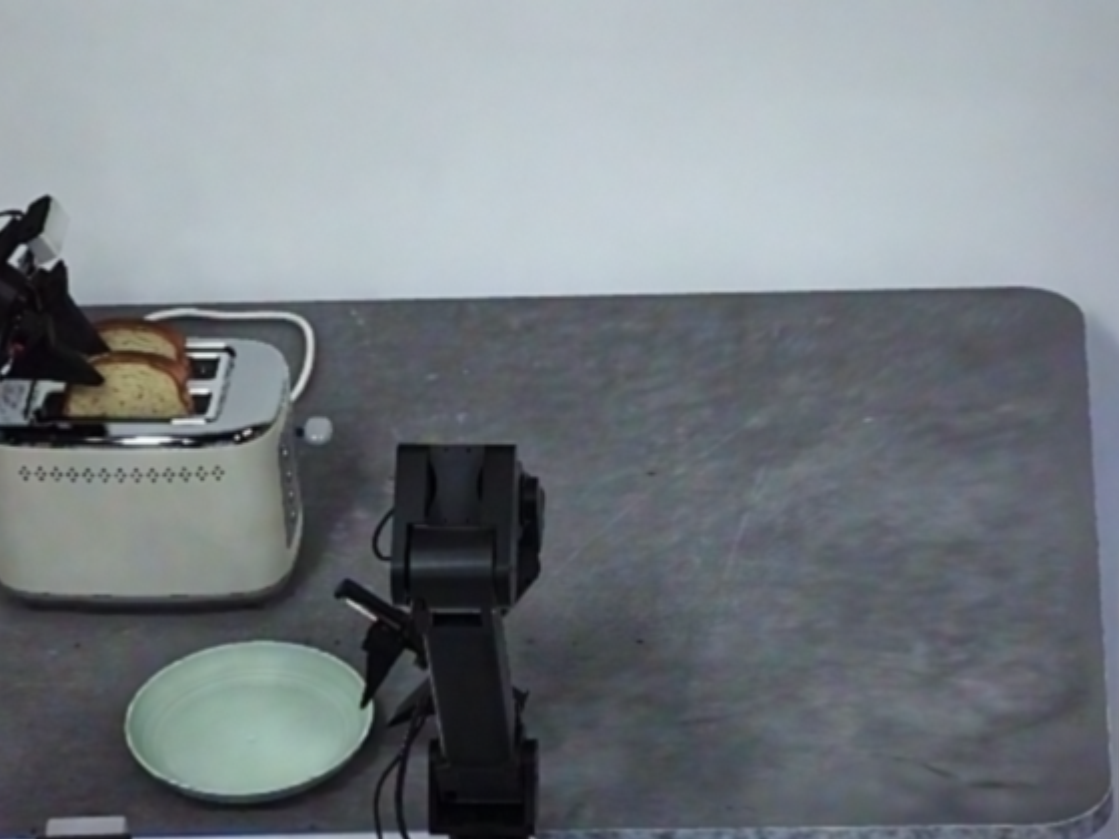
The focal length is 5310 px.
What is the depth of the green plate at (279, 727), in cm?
422.6
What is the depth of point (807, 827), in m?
4.09
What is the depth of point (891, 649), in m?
4.27
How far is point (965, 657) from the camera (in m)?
4.25
